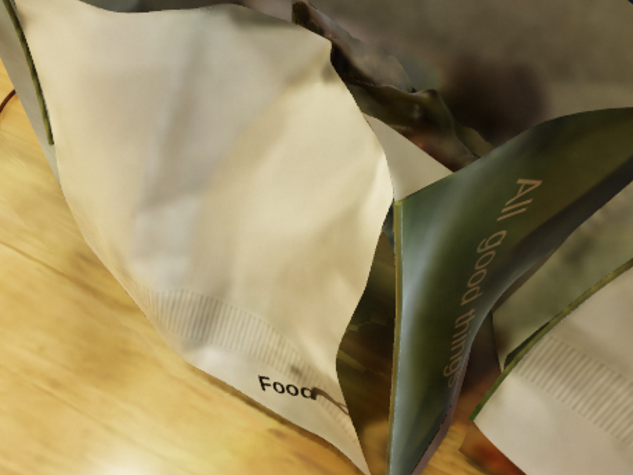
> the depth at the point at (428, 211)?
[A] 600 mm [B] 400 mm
[B] 400 mm
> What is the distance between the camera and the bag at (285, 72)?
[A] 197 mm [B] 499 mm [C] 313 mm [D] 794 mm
[B] 499 mm
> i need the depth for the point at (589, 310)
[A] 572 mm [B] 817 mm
[A] 572 mm
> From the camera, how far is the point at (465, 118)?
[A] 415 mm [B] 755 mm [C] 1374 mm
[B] 755 mm
